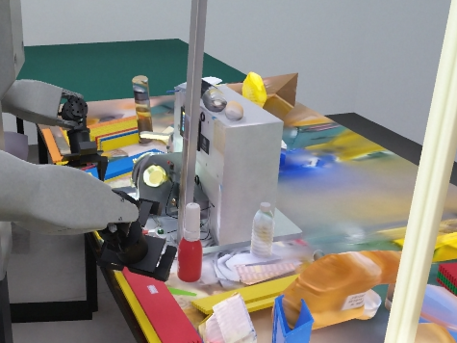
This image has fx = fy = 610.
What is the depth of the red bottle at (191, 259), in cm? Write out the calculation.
Actual size ~ 5.8 cm
Edge pixels: (177, 259), (201, 260)
Size in pixels = sqrt((201 - 177)**2 + (260 - 259)**2) = 24 px
Distance from the camera = focal length * actual size / size in pixels = 610 * 5.8 / 24 = 147.4 cm
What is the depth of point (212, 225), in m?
1.575
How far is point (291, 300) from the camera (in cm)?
117.8
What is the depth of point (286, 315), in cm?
120.4
